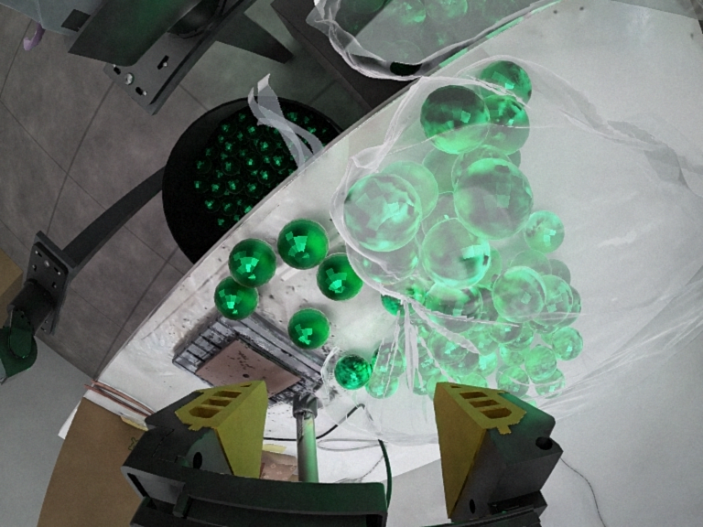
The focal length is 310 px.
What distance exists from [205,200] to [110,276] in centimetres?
85.5

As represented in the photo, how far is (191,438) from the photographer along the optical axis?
0.071 meters

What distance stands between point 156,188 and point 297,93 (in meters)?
0.510

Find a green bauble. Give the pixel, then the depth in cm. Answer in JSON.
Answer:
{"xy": [357, 369], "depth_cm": 39.8}

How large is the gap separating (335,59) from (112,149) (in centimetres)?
94.3

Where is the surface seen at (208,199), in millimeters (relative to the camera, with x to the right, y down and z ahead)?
(-384, -171, 772)

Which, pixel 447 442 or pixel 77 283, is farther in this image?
pixel 77 283

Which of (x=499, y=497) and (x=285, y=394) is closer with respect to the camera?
(x=499, y=497)

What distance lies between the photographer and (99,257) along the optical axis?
110.0 centimetres

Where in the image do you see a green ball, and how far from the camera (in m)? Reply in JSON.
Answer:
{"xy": [243, 301], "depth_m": 0.313}

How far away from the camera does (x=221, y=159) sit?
29.66 inches

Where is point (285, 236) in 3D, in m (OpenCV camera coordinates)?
(-0.061, -0.025, 0.282)

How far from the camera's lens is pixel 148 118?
2.754 ft

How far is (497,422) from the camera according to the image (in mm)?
84

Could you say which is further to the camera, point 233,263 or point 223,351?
point 223,351

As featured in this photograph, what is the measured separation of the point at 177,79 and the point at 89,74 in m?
1.045

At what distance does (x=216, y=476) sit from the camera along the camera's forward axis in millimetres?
59

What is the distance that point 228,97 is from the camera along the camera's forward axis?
2.793ft

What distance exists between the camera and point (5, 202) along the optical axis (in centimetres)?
85.2
